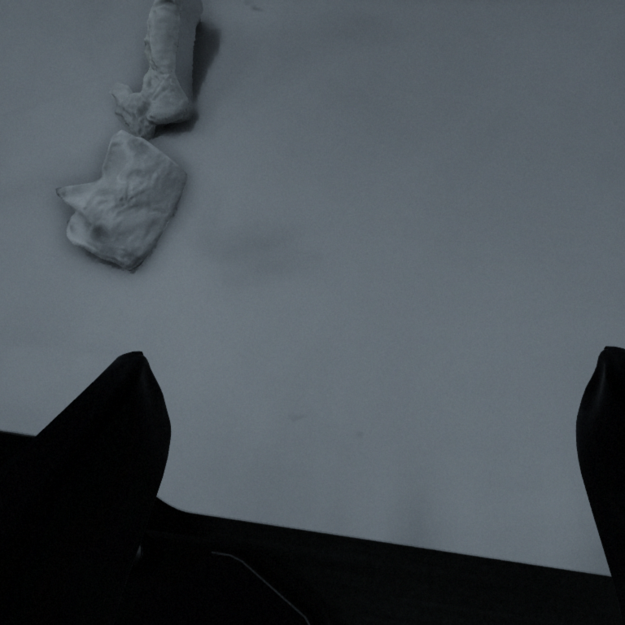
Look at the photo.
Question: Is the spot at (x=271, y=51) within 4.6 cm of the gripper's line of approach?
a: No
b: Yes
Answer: a

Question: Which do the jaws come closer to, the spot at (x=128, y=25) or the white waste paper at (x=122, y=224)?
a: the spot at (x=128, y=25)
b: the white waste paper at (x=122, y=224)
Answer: b

